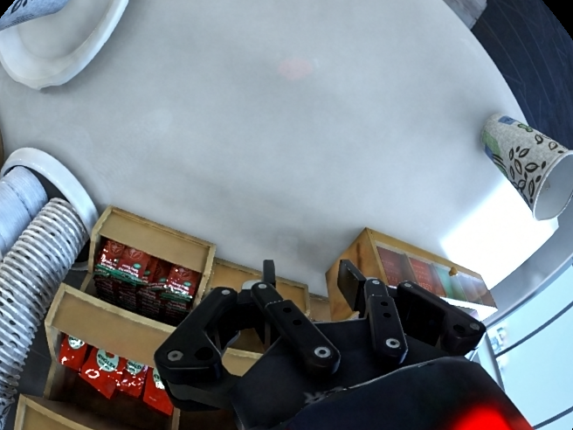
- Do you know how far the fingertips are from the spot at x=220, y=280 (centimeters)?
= 19.2
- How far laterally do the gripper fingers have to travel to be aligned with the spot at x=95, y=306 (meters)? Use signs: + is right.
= -0.209
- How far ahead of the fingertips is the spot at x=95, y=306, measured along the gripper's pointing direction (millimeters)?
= 23
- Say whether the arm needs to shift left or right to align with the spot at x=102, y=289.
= left
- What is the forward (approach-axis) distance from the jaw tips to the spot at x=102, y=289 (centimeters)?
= 10.8
